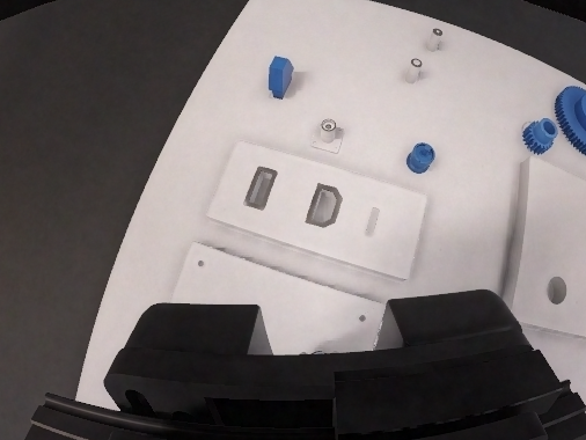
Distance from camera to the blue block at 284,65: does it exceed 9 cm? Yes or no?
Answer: yes
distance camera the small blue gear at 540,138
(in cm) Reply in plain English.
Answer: It's 18.0 cm away.
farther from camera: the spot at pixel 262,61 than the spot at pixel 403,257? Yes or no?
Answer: yes
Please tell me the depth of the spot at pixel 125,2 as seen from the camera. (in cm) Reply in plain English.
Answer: Estimated at 25.9 cm.
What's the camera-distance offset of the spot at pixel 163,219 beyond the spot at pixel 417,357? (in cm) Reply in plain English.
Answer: Roughly 15.9 cm.
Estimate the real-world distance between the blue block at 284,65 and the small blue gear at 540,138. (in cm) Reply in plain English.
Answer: It's about 17.5 cm.
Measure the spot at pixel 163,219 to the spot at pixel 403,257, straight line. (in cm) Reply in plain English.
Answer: Looks like 14.1 cm.
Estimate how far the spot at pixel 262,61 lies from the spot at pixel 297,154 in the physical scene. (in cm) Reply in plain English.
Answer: Roughly 7.9 cm.
